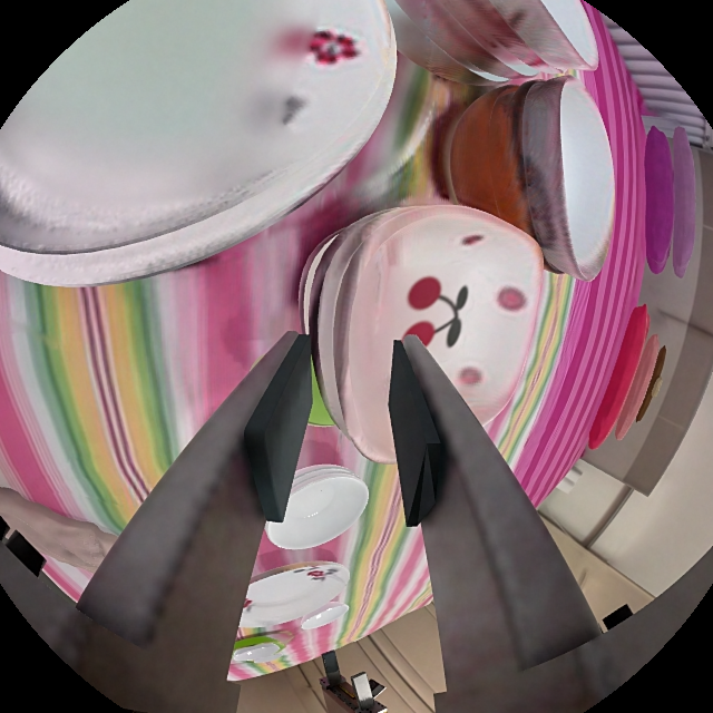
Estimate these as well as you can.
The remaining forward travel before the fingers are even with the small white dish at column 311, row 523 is 60 millimetres.
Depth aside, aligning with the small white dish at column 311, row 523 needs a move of 34 millimetres to the left and 160 millimetres down.
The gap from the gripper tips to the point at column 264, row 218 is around 54 millimetres.
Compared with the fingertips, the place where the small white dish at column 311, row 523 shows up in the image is lower.
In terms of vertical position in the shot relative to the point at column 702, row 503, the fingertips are further up.
